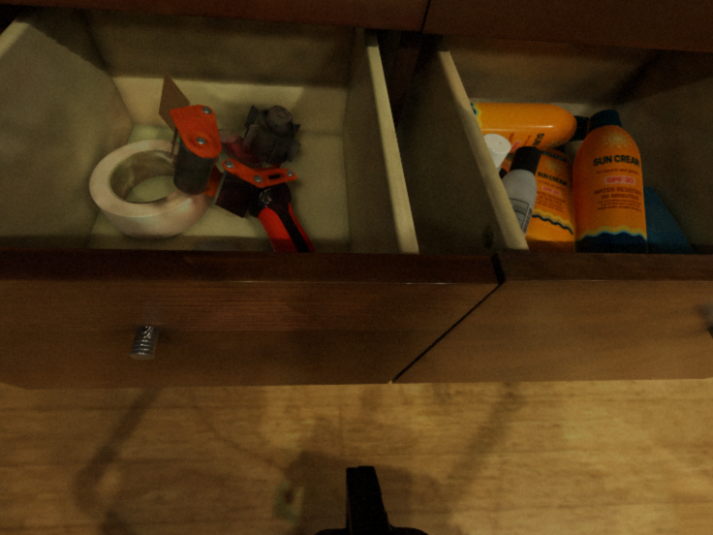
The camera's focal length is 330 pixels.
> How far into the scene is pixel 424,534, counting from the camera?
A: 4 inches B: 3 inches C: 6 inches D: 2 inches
A
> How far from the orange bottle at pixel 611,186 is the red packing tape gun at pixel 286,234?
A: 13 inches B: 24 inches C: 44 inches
A
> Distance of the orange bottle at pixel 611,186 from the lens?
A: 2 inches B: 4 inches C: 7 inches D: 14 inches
D
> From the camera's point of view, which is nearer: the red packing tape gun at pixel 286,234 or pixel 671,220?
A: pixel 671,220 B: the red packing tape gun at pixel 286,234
B
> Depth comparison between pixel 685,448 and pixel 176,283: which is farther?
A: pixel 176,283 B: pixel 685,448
B
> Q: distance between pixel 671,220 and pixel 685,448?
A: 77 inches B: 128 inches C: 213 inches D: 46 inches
D
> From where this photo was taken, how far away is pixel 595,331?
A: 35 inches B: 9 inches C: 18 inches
B
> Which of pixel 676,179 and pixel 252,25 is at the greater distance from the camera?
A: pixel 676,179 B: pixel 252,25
A
